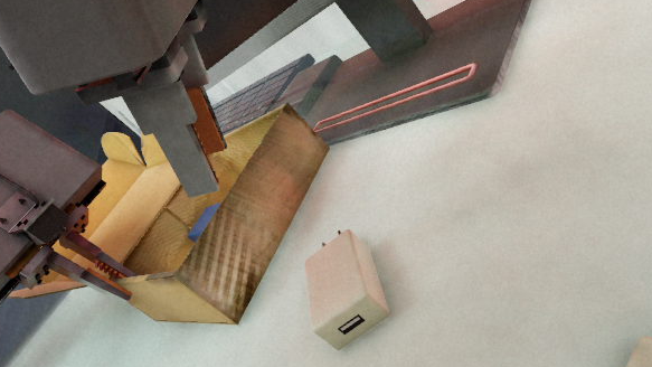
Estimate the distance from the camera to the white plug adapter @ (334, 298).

22.6cm

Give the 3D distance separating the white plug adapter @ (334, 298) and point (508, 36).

21.7cm

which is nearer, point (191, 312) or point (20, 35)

Point (20, 35)

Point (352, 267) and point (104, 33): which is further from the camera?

Point (352, 267)

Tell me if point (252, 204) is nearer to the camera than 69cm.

Yes

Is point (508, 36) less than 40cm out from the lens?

Yes

